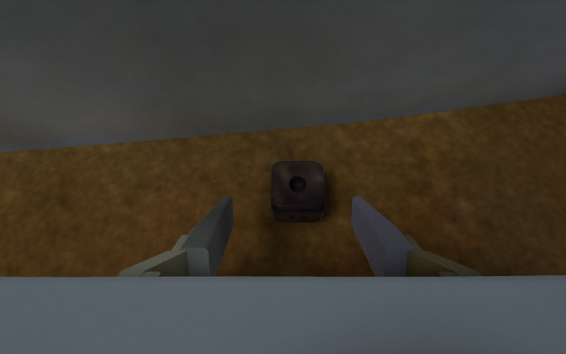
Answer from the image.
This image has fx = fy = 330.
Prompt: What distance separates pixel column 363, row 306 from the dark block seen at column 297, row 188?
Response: Somewhere around 5.9 inches.

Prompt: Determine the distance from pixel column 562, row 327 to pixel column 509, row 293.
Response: Best guess: 0.5 inches.

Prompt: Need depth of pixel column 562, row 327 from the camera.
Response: 2.9 inches from the camera.

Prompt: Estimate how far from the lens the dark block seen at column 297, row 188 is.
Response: 9.0 inches.

